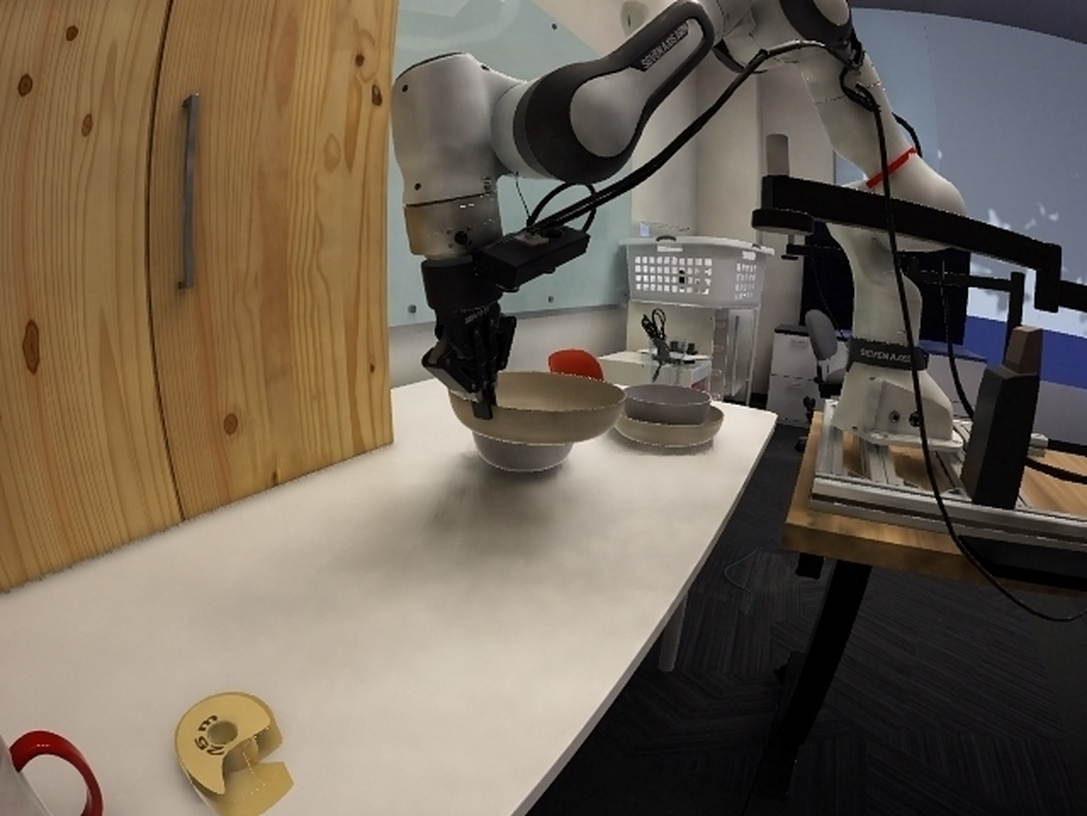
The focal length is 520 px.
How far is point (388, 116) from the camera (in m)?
0.74
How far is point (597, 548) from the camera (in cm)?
56.3
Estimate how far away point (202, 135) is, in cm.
48.8
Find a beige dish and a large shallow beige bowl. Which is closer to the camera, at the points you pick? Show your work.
Beige dish: at (542, 402), depth ≈ 73.2 cm
Large shallow beige bowl: at (625, 429), depth ≈ 90.8 cm
Comparison: 73.2 < 90.8
Answer: beige dish
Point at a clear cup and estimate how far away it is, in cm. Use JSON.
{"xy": [675, 351], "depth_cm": 118.5}
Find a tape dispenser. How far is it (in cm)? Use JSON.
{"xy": [204, 745], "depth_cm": 23.3}
